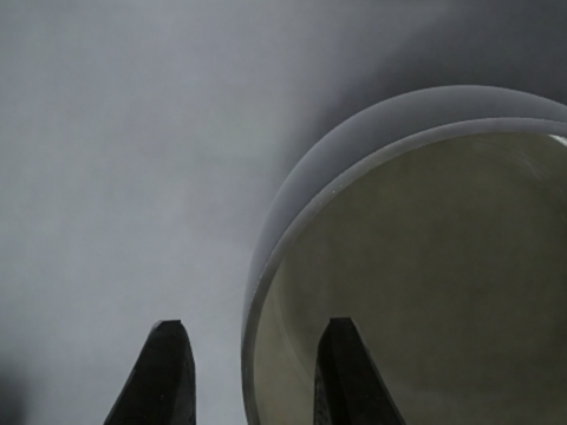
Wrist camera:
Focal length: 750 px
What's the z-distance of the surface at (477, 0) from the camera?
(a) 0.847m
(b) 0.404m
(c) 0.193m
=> c
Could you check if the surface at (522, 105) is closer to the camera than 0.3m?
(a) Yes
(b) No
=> a
